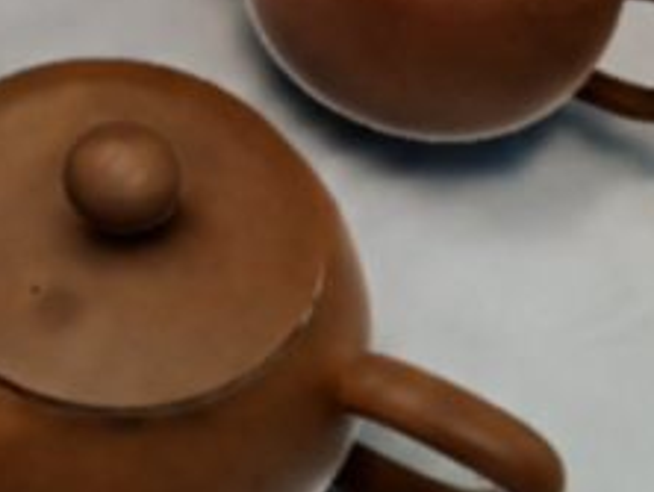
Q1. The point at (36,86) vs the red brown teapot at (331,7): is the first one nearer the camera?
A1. yep

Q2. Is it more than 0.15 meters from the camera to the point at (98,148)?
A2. nope

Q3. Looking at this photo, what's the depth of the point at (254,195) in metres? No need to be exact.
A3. 0.09

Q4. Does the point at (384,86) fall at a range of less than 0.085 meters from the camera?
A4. nope

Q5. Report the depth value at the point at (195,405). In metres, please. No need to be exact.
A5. 0.07

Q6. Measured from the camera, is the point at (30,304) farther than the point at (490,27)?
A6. nope

